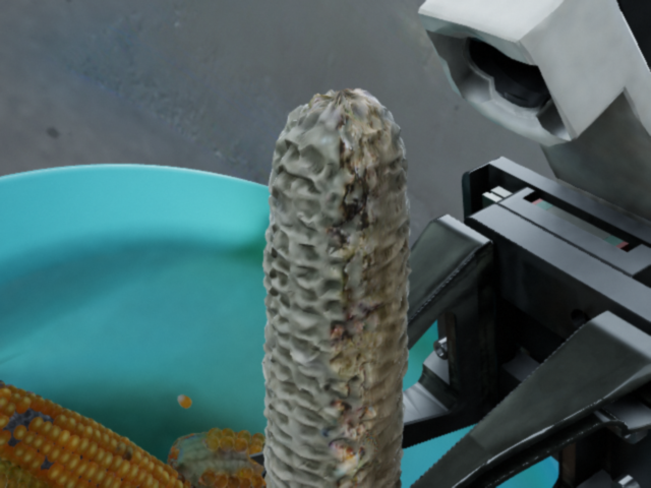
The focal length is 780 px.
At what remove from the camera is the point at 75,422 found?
349 mm

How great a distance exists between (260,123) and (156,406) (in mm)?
246

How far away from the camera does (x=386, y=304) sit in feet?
0.45

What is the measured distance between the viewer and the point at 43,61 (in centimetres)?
47.8

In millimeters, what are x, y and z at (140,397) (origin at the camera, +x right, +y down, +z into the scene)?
(-95, 79, 403)

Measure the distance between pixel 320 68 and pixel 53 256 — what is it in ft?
1.40

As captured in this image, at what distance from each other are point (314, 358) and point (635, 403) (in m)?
0.07

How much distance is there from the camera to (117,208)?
0.29 meters

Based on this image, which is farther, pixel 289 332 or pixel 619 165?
pixel 619 165

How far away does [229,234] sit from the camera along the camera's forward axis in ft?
1.03

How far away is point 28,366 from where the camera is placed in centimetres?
34.5

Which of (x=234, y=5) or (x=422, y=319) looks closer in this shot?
(x=422, y=319)

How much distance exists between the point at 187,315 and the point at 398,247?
0.774 ft

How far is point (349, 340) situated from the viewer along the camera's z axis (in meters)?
0.14

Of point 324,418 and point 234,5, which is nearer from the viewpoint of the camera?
point 324,418

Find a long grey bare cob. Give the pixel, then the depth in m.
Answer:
(329, 226), 0.127 m

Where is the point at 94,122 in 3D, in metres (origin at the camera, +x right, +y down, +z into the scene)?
(-0.142, -0.075, 0.482)

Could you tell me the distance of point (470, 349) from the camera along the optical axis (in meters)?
0.21
